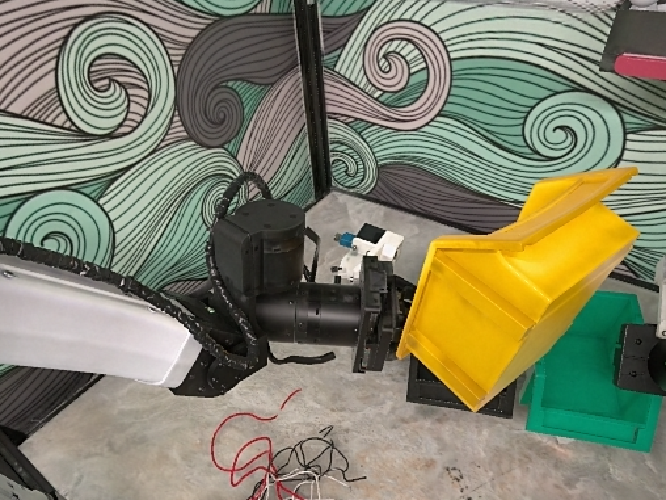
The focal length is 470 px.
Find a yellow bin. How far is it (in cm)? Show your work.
Location: (458, 331)
Opposite edges: (431, 371), (590, 170)
Size in pixels = √((590 − 431)² + (371 − 170)²) = 256 px
Real size ≈ 17.9 cm
Depth = focal length × real size ÷ size in pixels = 470 × 17.9 ÷ 256 = 32.9 cm
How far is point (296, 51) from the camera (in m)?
0.835
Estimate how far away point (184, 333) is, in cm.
32.5
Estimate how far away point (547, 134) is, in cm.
70.1
